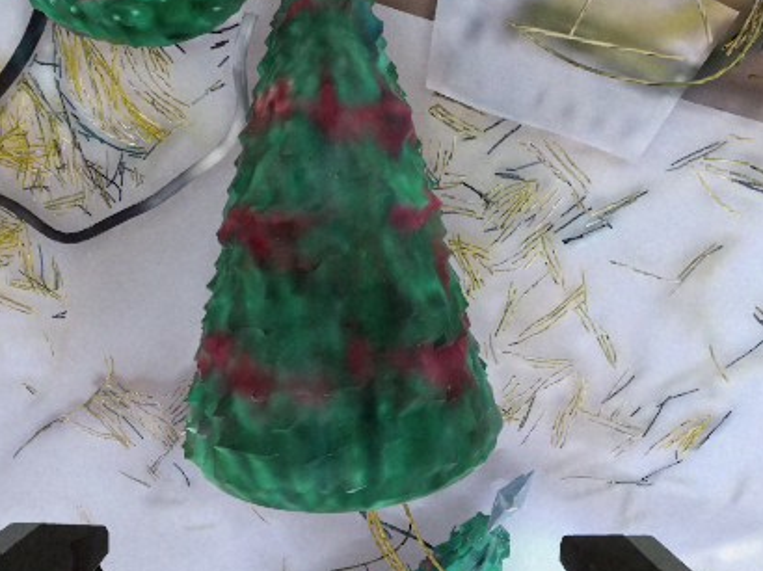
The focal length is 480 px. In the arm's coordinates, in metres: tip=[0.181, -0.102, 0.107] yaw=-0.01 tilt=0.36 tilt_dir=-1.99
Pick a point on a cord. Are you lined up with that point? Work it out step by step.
Cord: at (175, 185)
Going straight down, the gripper lands at: (363, 444)
Gap right in the picture: about -0.089 m
Gap up in the picture: about 0.045 m
Picture right, in the arm's axes = (cos(yaw), sin(yaw)) = (cos(-0.01), sin(-0.01)) = (1.000, -0.010)
Picture up, in the arm's axes = (-sin(yaw), cos(yaw)) = (0.010, 1.000)
Move = gap right * picture right + gap up * picture up = -0.089 * (1.000, -0.010) + 0.045 * (0.010, 1.000) = (-0.089, 0.046) m
Goal = tip + move = (0.181, -0.102) + (-0.089, 0.046) = (0.092, -0.056) m
Distance to move = sqrt((-0.089)^2 + 0.046^2) = 0.100 m
Lined up (within 0.02 m)? 0.100 >= 0.02, so no
